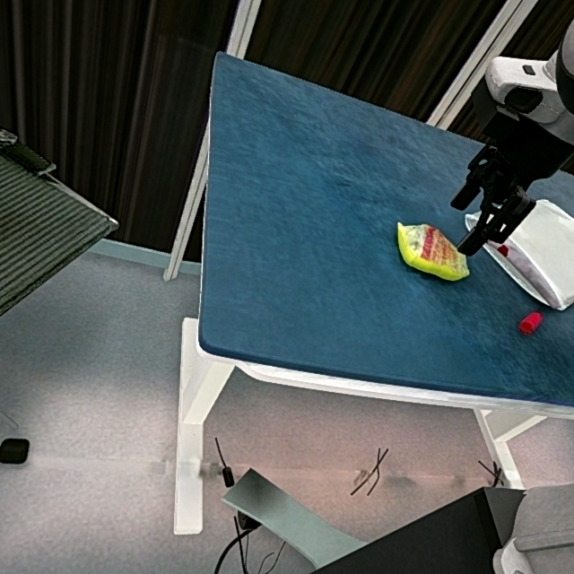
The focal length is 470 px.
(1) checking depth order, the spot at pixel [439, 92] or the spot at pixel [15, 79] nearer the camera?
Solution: The spot at pixel [15, 79].
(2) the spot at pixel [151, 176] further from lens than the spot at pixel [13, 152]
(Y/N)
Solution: Y.
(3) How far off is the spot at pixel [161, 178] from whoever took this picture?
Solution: 1128 millimeters.
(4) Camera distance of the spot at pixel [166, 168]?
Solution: 1107 millimeters.
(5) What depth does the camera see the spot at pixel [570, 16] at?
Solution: 1022 millimeters.
